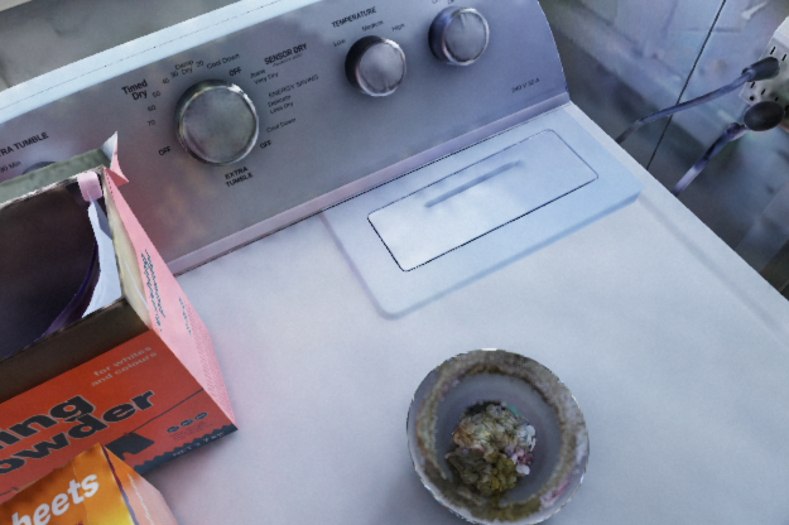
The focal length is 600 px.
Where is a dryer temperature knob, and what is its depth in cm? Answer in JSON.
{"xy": [383, 67], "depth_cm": 53.3}
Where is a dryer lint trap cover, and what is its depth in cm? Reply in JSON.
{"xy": [409, 230], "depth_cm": 57.7}
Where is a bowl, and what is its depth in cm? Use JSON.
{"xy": [446, 407], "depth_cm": 46.5}
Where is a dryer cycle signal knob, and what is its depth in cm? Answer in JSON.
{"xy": [460, 32], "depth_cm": 54.5}
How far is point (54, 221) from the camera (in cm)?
37.2
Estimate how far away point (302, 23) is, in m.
0.52
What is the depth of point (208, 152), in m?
0.51
